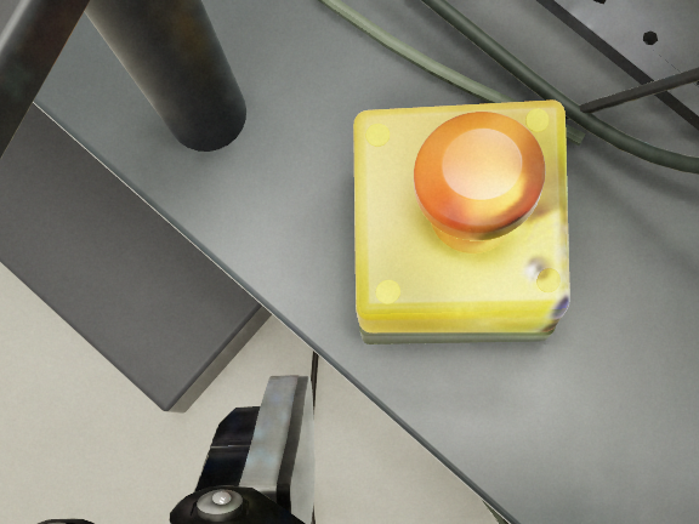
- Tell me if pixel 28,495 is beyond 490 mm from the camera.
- yes
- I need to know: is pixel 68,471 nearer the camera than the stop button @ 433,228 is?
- no
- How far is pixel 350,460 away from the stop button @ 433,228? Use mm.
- 817 mm
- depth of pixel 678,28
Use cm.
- 36.6 cm
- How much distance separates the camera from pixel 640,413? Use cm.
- 35.0 cm
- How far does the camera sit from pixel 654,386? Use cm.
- 35.2 cm
